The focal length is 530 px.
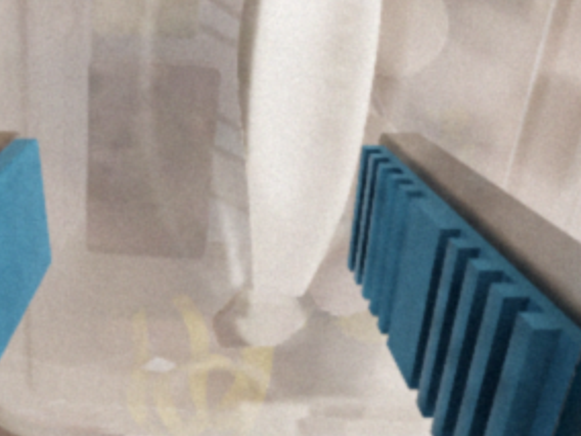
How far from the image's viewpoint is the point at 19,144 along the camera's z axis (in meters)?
0.070

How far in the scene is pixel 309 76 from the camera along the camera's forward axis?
0.416 ft

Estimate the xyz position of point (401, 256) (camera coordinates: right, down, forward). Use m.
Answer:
(0.012, 0.004, 0.066)

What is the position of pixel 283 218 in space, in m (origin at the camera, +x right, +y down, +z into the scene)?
(-0.003, 0.000, 0.139)

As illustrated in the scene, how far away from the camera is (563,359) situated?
0.138ft

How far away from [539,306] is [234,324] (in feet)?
0.371

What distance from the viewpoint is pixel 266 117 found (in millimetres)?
128

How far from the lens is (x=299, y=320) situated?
153mm

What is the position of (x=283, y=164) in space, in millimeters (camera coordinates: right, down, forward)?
(-3, -13, 133)

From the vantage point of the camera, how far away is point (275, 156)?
132mm

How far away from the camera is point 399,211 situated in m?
0.067

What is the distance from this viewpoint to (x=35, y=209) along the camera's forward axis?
0.073 metres

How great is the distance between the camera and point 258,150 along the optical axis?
131 millimetres
